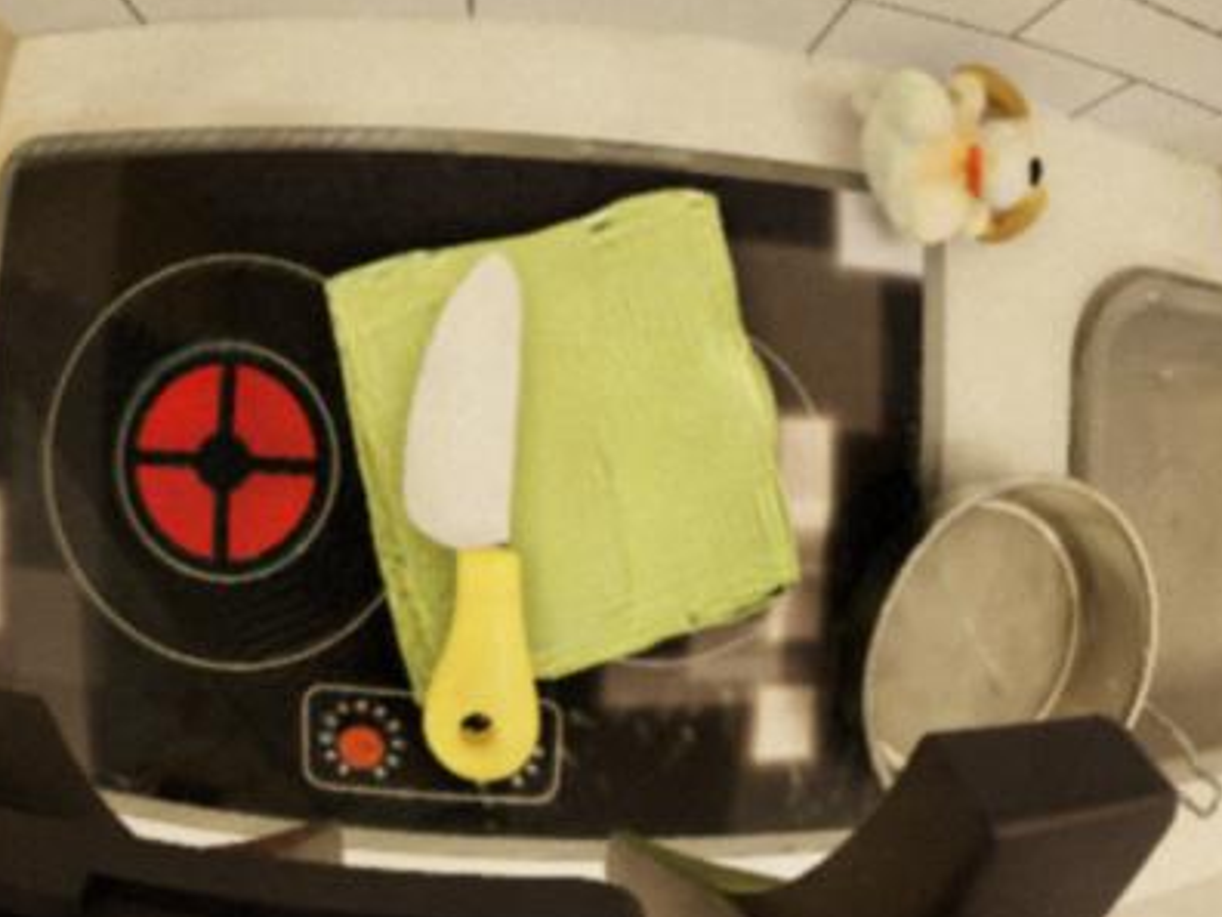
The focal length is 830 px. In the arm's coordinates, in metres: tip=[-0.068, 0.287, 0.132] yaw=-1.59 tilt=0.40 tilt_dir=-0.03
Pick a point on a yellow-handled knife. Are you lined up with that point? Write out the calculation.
Yellow-handled knife: at (473, 325)
Spot straight below the gripper: (477, 771)
Error right in the picture ~ -0.005 m
Error up in the picture ~ 0.106 m
Picture right, in the arm's axes = (cos(yaw), sin(yaw)) = (cos(-1.59), sin(-1.59)) = (-0.019, -1.000)
Picture up, in the arm's axes = (-sin(yaw), cos(yaw)) = (1.000, -0.019)
Move = error right * picture right + error up * picture up = -0.005 * (-0.019, -1.000) + 0.106 * (1.000, -0.019) = (0.106, 0.003) m
Goal = tip + move = (-0.068, 0.287) + (0.106, 0.003) = (0.038, 0.290) m
Distance to move = sqrt(0.106**2 + 0.003**2) = 0.106 m
Lined up (within 0.02 m)? 0.106 >= 0.02, so no
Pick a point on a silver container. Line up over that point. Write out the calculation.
Silver container: at (942, 606)
Spot straight below the gripper: (477, 771)
Error right in the picture ~ 0.128 m
Error up in the picture ~ 0.037 m
Picture right, in the arm's axes = (cos(yaw), sin(yaw)) = (cos(-1.59), sin(-1.59)) = (-0.019, -1.000)
Picture up, in the arm's axes = (-sin(yaw), cos(yaw)) = (1.000, -0.019)
Move = error right * picture right + error up * picture up = 0.128 * (-0.019, -1.000) + 0.037 * (1.000, -0.019) = (0.035, -0.129) m
Goal = tip + move = (-0.068, 0.287) + (0.035, -0.129) = (-0.033, 0.158) m
Distance to move = sqrt(0.035**2 + (-0.129)**2) = 0.134 m
Lined up before moving (within 0.02 m)? 0.134 >= 0.02, so no
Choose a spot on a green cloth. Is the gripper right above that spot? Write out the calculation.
Green cloth: at (624, 381)
Spot straight below the gripper: (477, 771)
Error right in the picture ~ 0.032 m
Error up in the picture ~ 0.095 m
Picture right, in the arm's axes = (cos(yaw), sin(yaw)) = (cos(-1.59), sin(-1.59)) = (-0.019, -1.000)
Picture up, in the arm's axes = (-sin(yaw), cos(yaw)) = (1.000, -0.019)
Move = error right * picture right + error up * picture up = 0.032 * (-0.019, -1.000) + 0.095 * (1.000, -0.019) = (0.094, -0.034) m
Goal = tip + move = (-0.068, 0.287) + (0.094, -0.034) = (0.026, 0.253) m
Distance to move = sqrt(0.094**2 + (-0.034)**2) = 0.100 m
Lined up (within 0.02 m)? 0.100 >= 0.02, so no
